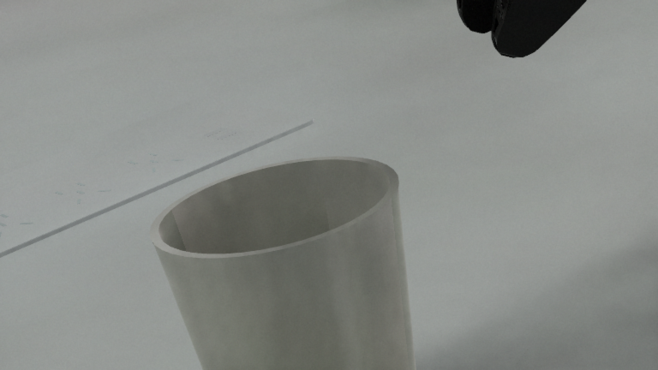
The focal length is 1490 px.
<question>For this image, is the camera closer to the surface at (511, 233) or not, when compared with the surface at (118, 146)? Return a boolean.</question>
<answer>True</answer>
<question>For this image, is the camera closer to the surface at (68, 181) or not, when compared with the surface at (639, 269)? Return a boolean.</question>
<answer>False</answer>
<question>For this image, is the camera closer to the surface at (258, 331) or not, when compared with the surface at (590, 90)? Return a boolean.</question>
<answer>True</answer>
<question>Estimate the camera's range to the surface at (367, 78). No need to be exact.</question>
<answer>32 inches.</answer>
